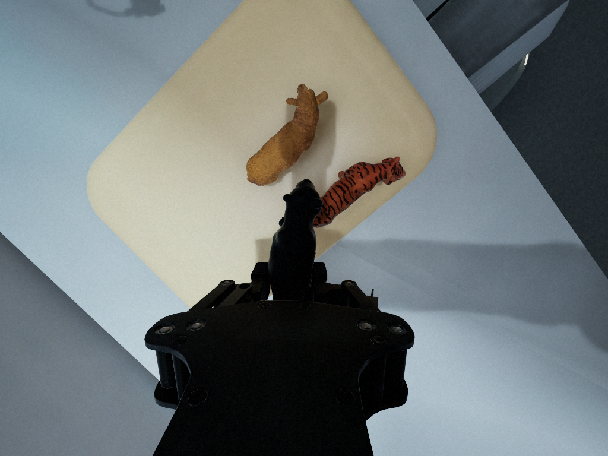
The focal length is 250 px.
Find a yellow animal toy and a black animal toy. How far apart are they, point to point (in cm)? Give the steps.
Yellow animal toy: pixel (307, 108), depth ≈ 18.2 cm
Black animal toy: pixel (294, 261), depth ≈ 13.5 cm
Gap in the image plane ≈ 10.3 cm
Depth gap = 18.2 - 13.5 = 4.7 cm
Distance = sqrt(gap in the image plane^2 + depth gap^2) = sqrt(10.3^2 + 4.7^2) = 11.3 cm
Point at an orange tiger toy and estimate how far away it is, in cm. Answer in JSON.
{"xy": [347, 193], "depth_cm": 20.5}
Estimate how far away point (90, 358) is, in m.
0.362
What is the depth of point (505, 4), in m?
0.507
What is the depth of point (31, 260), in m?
0.368
